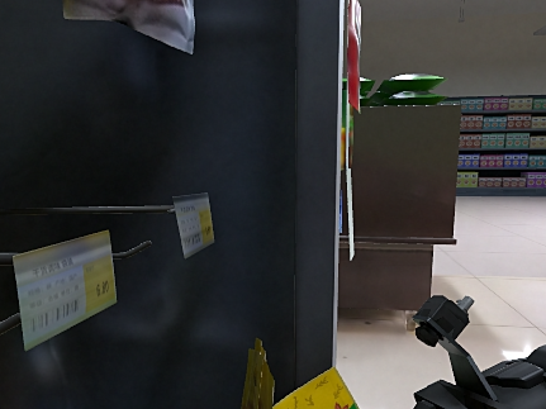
The distance from the camera to the surface at (385, 81) is 173 cm.
The Euclidean distance from the surface at (447, 307) to the price tag near (55, 272) measures 27 cm.
From the viewpoint of this photo, the price tag near (55, 272) is 18 cm away.
Relative to the camera, the surface at (53, 331) sits at a depth of 17 cm.
